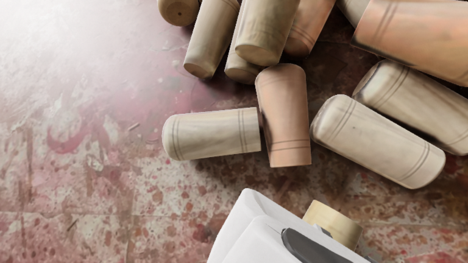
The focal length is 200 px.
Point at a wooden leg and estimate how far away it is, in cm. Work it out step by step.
Pixel: (285, 136)
Endpoints: (279, 64), (286, 166)
Span in the image = sqrt((286 - 279)^2 + (166 - 64)^2) = 102 px
True span: about 12.5 cm
Distance = focal length * true span / span in the image = 200 * 12.5 / 102 = 24.5 cm
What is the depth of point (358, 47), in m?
0.231
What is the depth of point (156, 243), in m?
0.287
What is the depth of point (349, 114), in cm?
21.8
